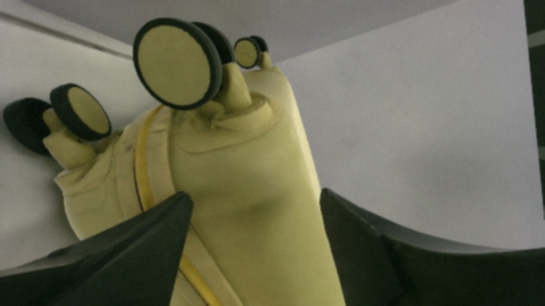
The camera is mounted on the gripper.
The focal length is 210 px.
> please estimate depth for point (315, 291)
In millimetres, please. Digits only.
208
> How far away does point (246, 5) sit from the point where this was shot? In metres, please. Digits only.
0.343
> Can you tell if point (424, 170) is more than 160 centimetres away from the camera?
No
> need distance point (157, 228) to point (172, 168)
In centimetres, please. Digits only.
6.3
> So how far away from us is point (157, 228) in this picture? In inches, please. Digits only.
3.7
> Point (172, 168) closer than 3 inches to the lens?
No
